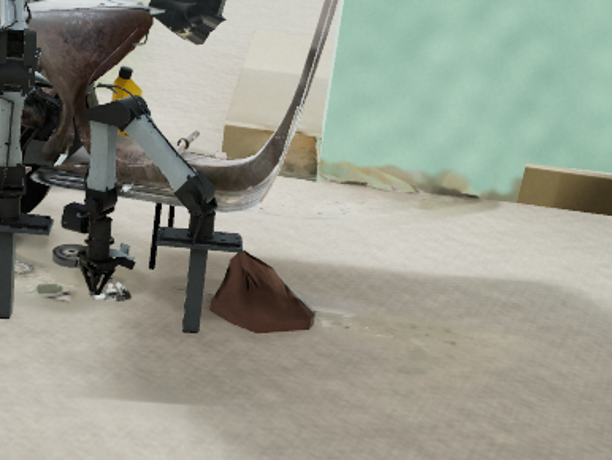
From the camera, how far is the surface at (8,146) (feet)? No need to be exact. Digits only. 7
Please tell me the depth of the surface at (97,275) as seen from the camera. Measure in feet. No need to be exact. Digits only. 8
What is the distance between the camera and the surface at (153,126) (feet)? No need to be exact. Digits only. 8
